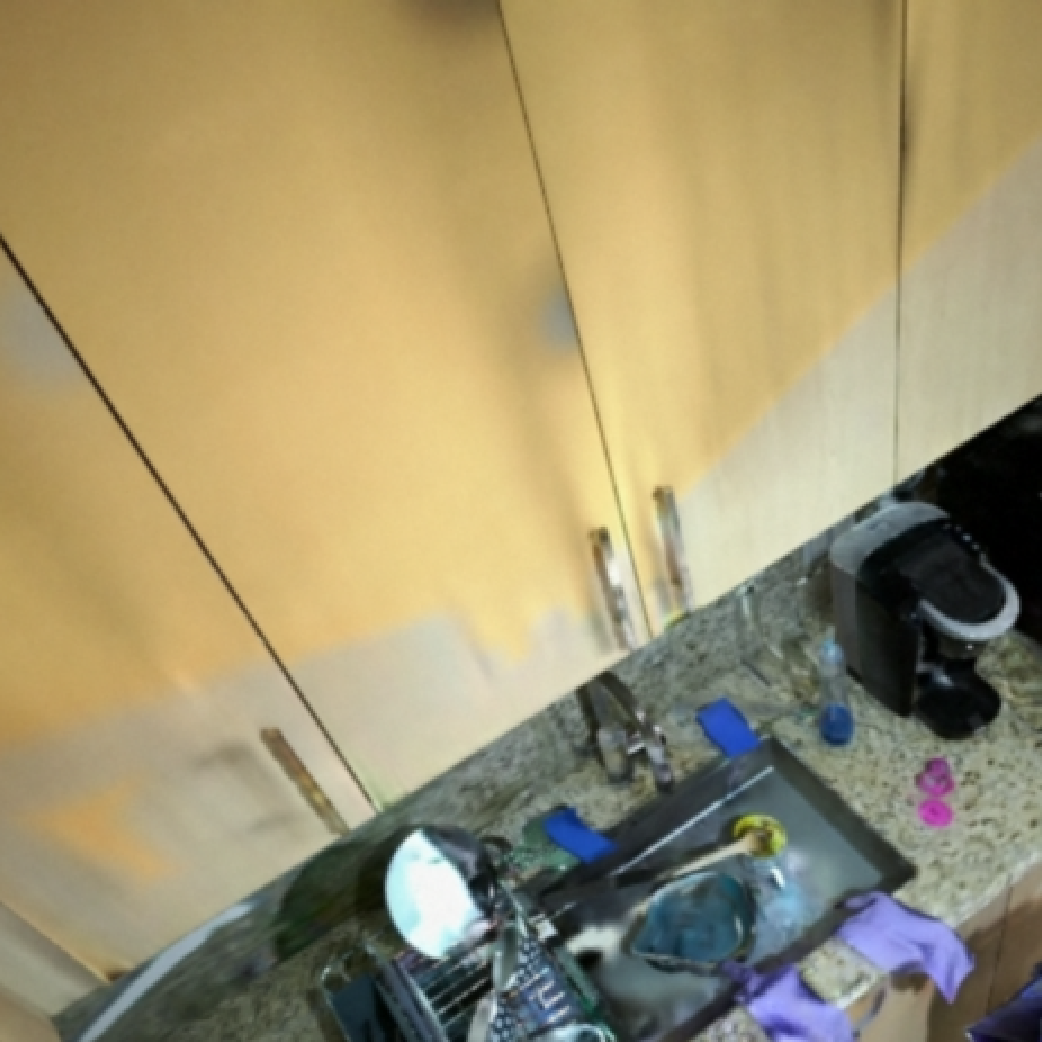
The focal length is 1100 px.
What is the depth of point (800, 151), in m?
1.043
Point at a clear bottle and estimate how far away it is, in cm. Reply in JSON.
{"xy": [838, 721], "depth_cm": 184.2}
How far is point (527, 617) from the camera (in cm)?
124.0
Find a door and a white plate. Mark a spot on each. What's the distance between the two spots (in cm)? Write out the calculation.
Door: at (689, 286), depth ≈ 107.4 cm
White plate: at (419, 903), depth ≈ 168.7 cm
Difference in the image plane ≈ 80.9 cm
Depth difference = 168.7 - 107.4 = 61.3 cm
Total distance = √(difference in the image plane² + depth difference²) = √(80.9² + 61.3²) = 101.5 cm
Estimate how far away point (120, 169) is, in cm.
75.6
